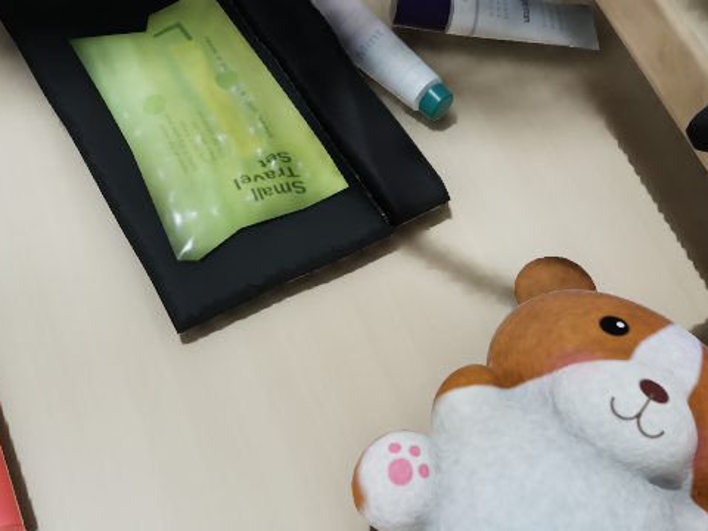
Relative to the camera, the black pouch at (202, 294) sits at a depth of 345 mm.
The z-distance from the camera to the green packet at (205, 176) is 363 mm.
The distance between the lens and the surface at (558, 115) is 422 mm.
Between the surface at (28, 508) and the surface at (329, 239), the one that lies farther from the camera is the surface at (329, 239).
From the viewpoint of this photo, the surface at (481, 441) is 295 mm away.
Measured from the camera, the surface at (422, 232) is 383 mm away.
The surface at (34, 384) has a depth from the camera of 333 mm.
